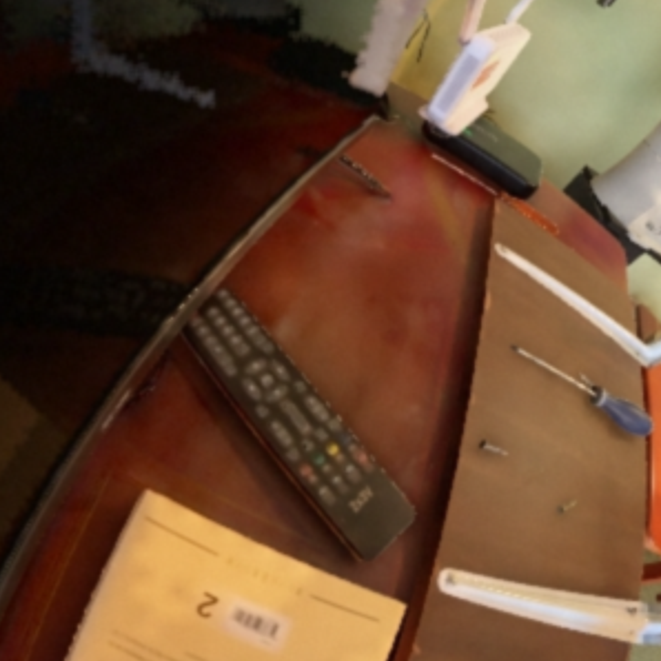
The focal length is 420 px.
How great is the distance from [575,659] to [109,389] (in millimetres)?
372

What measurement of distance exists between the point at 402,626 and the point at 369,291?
259 mm

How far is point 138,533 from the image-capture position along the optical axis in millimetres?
173

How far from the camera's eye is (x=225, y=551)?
18.1cm

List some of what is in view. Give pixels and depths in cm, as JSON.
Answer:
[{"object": "black power box", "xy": [489, 160], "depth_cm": 49.9}, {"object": "black remote control", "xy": [342, 469], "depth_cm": 24.9}, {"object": "white router", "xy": [446, 112], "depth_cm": 44.7}, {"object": "blue handled screwdriver", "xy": [639, 422], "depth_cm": 32.2}, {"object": "brown wooden board", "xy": [548, 584], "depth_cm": 24.1}]

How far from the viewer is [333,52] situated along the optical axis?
210 millimetres

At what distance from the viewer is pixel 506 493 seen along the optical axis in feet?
0.89

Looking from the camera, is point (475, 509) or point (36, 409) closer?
point (36, 409)

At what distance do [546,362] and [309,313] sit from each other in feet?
0.71

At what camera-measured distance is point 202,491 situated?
9.30 inches

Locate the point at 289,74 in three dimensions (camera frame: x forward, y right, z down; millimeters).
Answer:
(183, -21, -128)

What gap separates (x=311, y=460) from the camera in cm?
24.7

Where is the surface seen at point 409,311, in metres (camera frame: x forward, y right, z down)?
(0.355, 0.066, -0.017)

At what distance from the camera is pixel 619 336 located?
0.41 meters

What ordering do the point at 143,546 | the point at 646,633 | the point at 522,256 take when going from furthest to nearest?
the point at 522,256 → the point at 646,633 → the point at 143,546

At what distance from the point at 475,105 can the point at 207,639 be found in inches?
25.73

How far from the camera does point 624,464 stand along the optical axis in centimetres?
32.2

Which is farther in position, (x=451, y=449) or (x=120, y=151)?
(x=451, y=449)
